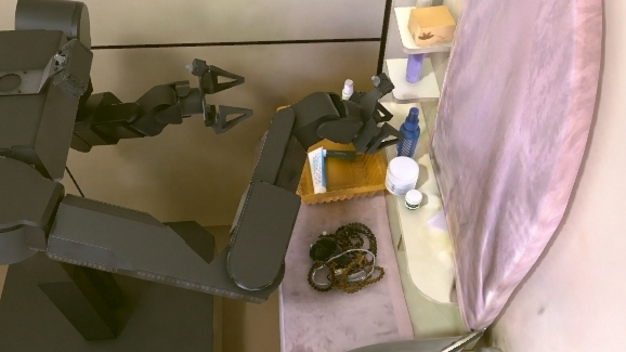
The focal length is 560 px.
Is it the dark bead necklace at (346, 232) or the tan carton that's closer to the camera?
(A) the dark bead necklace
(B) the tan carton
(B)
Confirm or deny: the tan carton is wider than 0.034 metres.
(A) No
(B) Yes
(B)
Give an estimate of the distance between the dark bead necklace at (346, 232) and the tan carton at (433, 29).
(A) 0.701 metres
(B) 0.437 metres
(B)
